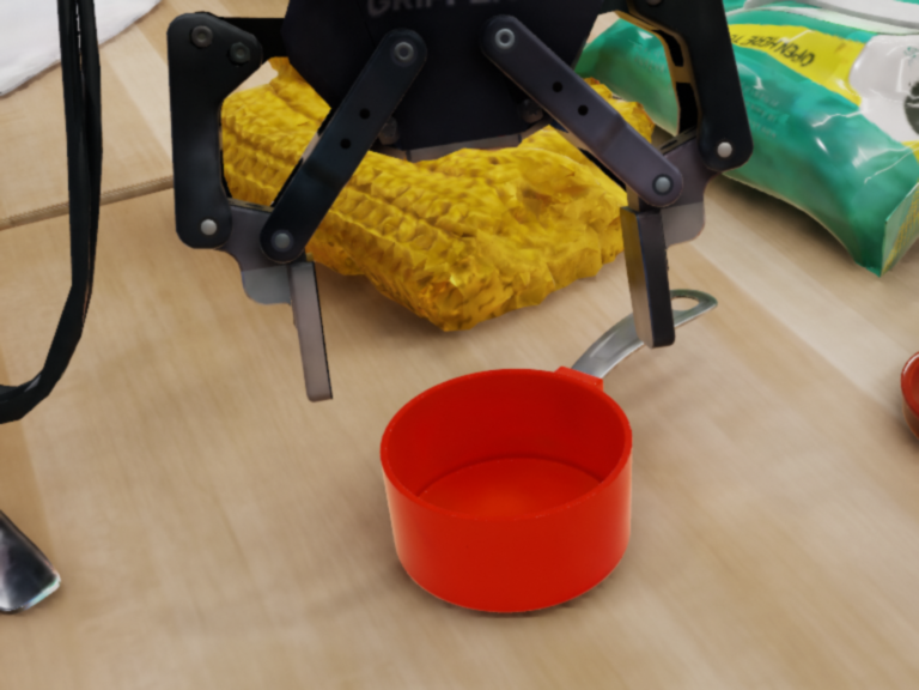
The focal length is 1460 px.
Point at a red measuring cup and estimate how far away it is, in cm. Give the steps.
Position in the image: (525, 507)
Edges: (392, 532), (631, 445)
Apparent size = √((631 − 392)² + (532 − 445)²) = 254 px
Real size ≈ 7.4 cm
Distance from the camera = focal length × real size / apparent size = 1460 × 7.4 / 254 = 42.5 cm
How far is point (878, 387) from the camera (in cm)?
48.9
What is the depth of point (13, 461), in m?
0.494
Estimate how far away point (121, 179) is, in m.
0.672
